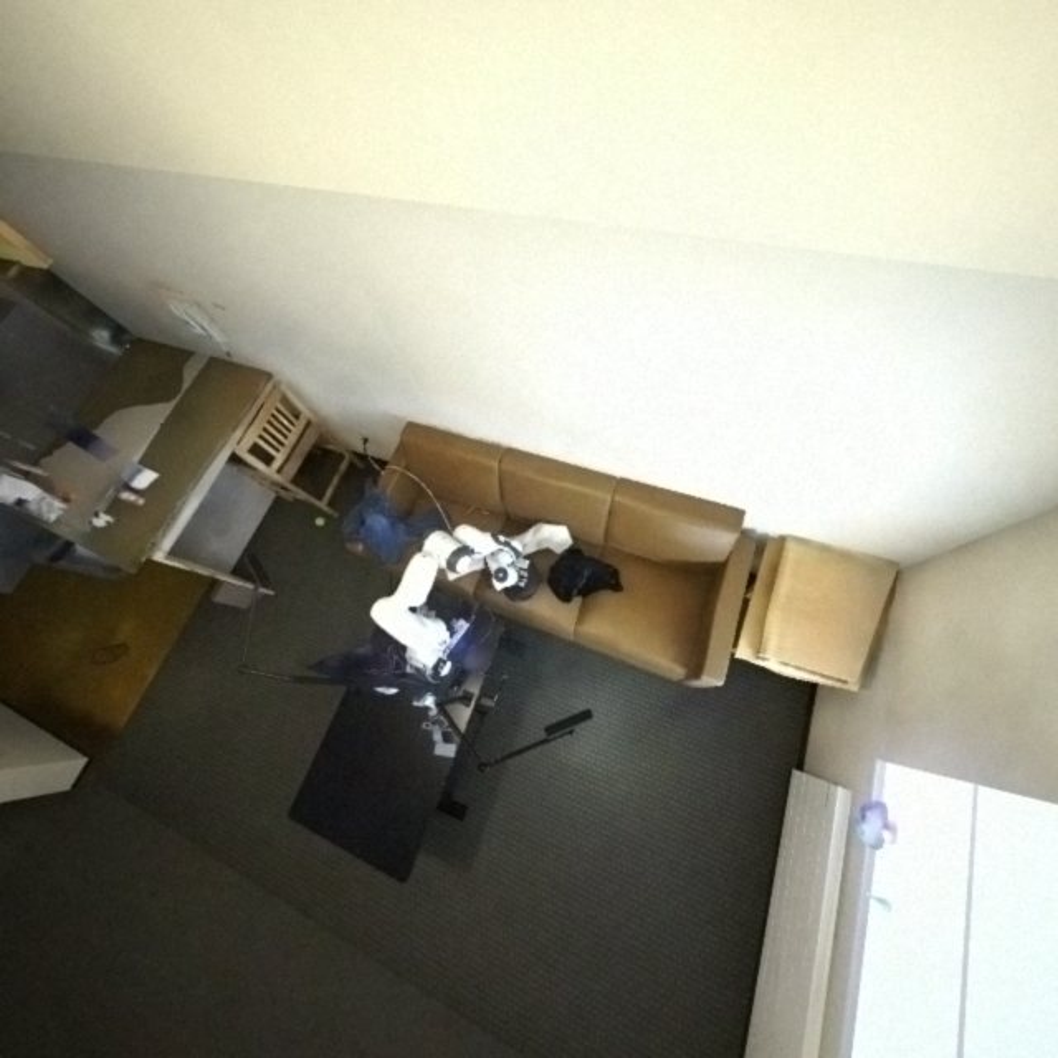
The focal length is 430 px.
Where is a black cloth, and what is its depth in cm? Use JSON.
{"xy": [586, 569], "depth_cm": 218.6}
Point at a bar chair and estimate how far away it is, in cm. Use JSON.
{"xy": [285, 455], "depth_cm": 257.4}
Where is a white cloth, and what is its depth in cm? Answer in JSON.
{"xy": [536, 539], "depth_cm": 233.5}
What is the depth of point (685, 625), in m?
2.130
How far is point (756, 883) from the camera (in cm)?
208.3
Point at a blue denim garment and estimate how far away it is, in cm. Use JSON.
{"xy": [386, 533], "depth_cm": 234.9}
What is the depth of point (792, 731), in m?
2.278
